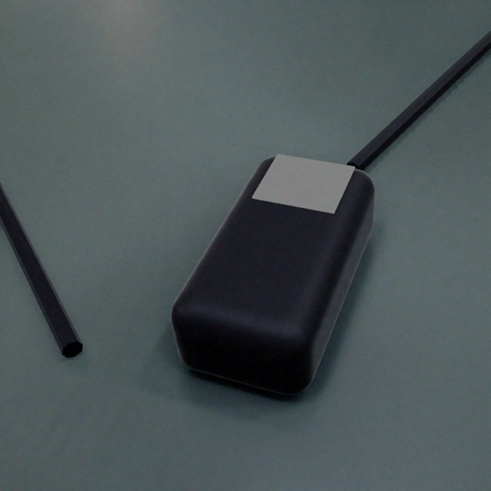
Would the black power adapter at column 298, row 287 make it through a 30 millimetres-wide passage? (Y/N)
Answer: N
